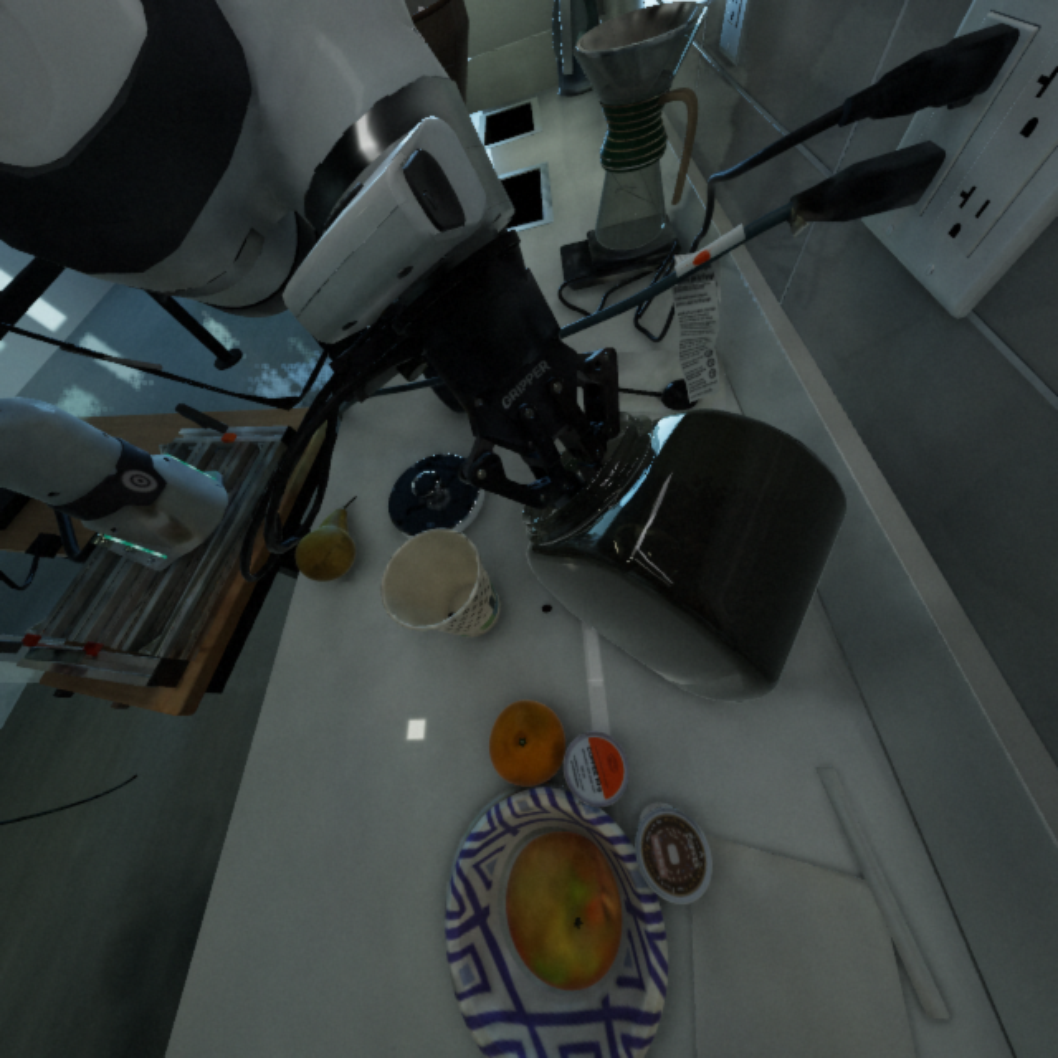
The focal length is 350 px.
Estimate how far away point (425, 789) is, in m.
0.327
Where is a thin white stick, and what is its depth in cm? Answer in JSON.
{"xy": [905, 946], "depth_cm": 23.0}
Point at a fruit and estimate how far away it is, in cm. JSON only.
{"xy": [569, 875], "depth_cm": 23.7}
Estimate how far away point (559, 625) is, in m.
0.369
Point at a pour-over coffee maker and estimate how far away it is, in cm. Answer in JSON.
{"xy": [633, 207], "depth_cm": 54.2}
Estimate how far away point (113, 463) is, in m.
0.470
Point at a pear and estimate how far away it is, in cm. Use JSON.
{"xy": [313, 551], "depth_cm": 40.0}
